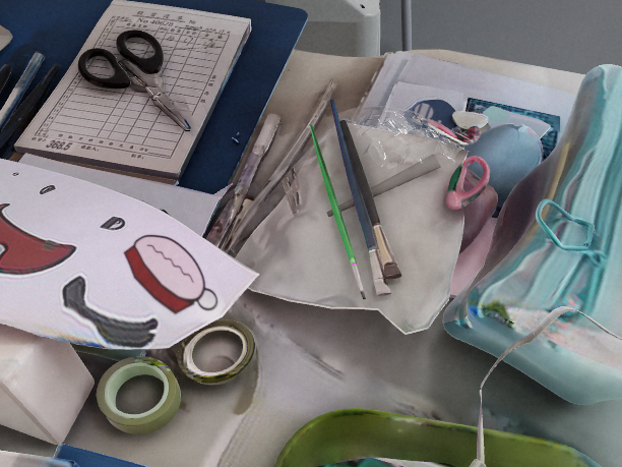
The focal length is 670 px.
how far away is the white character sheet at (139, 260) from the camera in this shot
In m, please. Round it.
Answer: It's about 0.35 m away.
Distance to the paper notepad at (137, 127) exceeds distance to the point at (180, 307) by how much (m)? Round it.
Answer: 0.15 m.
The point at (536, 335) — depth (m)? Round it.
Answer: It's about 0.30 m away.
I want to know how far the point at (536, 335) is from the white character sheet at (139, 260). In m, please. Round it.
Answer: Roughly 0.20 m.
